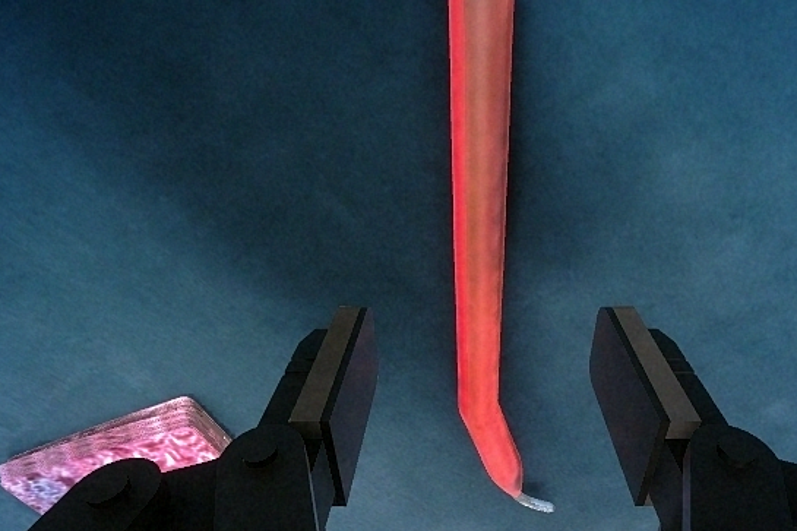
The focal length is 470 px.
Q: Is the arm lined up on the long red stick, give or take 1 inch? Yes or no?
A: no
Q: In 3D, how far are the fingertips from point column 9, row 302? Roughly is fine.
A: I'd put it at 6 inches.
Q: I need the offset from my fingertips to point column 654, row 113 along my own left/right, up/down and forward/back axes. Roughly is fine.
A: The fingertips need to go 2 inches right, 2 inches up and 1 inch forward.
Q: left/right distance from the fingertips to point column 791, row 318
Roughly is fine.
A: Just about 4 inches right.
Q: From the camera, how far is the long red stick? Roughly is fine.
A: The depth is 4 inches.
